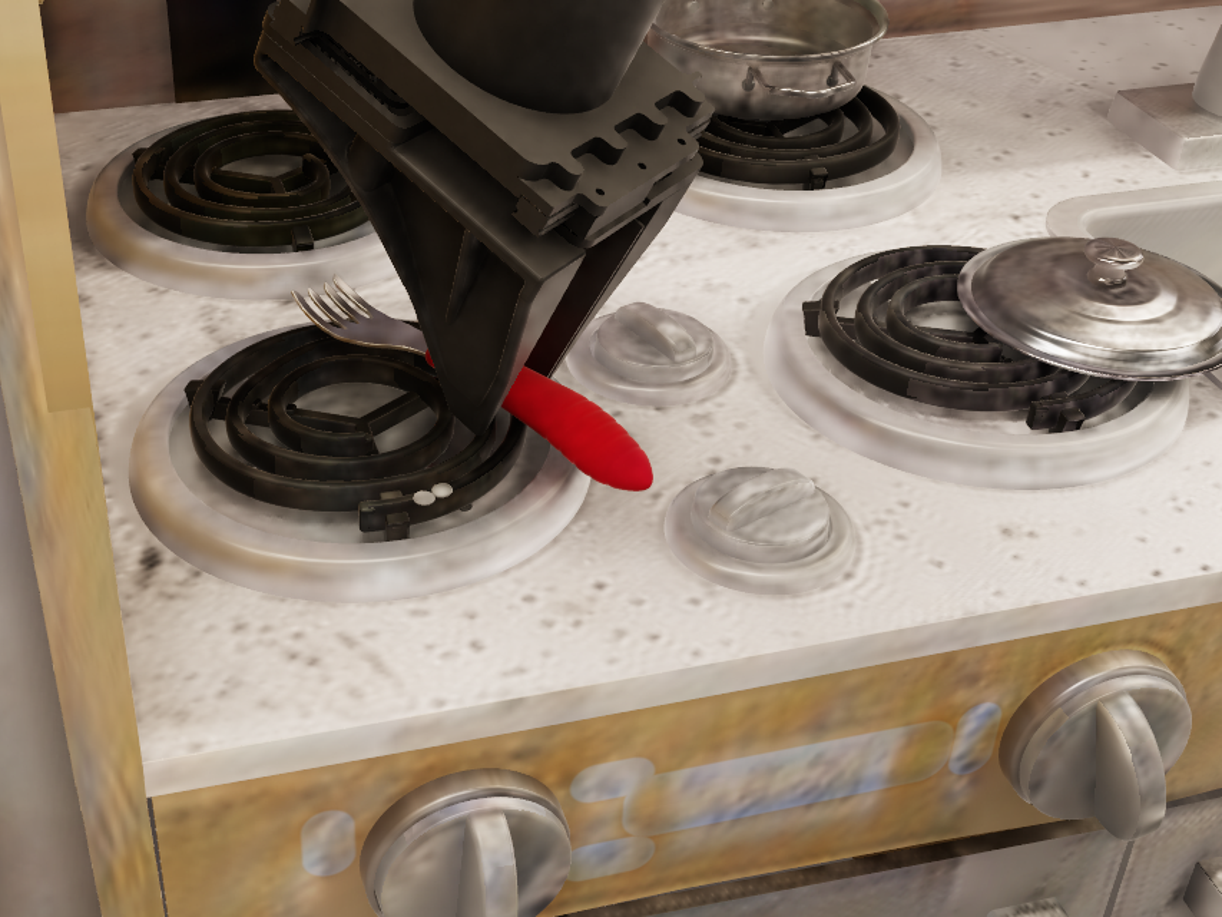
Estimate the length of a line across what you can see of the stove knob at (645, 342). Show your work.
Actual span ≈ 3.8 cm
Endpoints: (597, 330), (711, 360)
Span in pixels = √((711 − 597)² + (360 − 330)²) = 118 px
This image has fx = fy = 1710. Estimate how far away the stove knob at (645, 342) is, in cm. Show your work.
Depth = focal length × actual span / span in pixels = 1710 × 3.8 / 118 = 55.1 cm
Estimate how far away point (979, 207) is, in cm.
65.4
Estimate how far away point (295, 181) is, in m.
0.640
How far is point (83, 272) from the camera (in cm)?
60.0
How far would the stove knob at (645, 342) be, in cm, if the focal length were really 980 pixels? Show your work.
Depth = focal length × actual span / span in pixels = 980 × 3.8 / 118 = 31.6 cm
